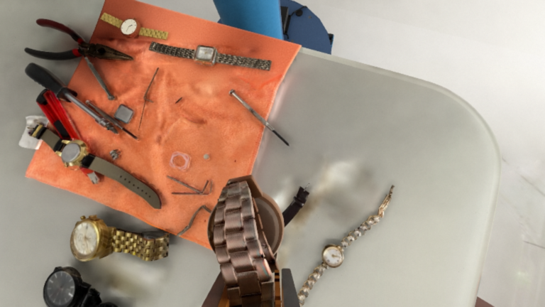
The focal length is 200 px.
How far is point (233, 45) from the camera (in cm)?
26.6
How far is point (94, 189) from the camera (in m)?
0.259
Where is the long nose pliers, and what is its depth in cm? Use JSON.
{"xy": [101, 54], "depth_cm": 27.4}
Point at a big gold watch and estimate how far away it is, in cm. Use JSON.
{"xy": [150, 249], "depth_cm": 22.3}
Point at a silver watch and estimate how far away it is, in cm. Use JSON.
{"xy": [203, 57], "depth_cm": 26.0}
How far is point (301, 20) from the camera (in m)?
0.806
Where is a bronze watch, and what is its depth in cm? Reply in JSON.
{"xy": [246, 229], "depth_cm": 7.7}
